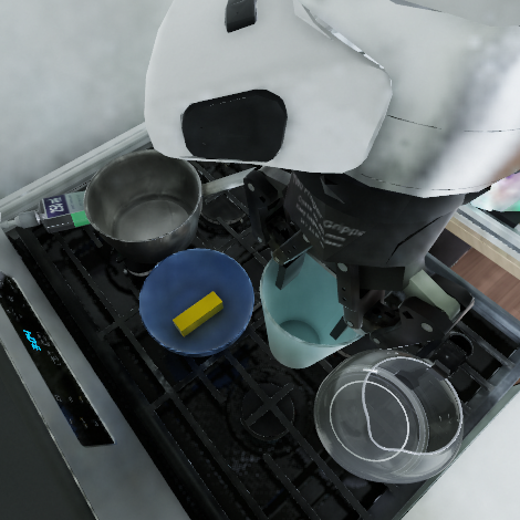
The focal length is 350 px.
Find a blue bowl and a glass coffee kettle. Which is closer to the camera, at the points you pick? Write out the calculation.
Blue bowl: pixel (197, 268), depth: about 58.4 cm
Glass coffee kettle: pixel (384, 425), depth: about 48.2 cm
Compare the depths: 48.2 < 58.4
Closer to the camera: glass coffee kettle
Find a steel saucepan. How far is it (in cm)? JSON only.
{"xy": [138, 217], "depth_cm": 66.9}
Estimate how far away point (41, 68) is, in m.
0.601
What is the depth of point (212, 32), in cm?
10.3
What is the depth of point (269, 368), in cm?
58.8
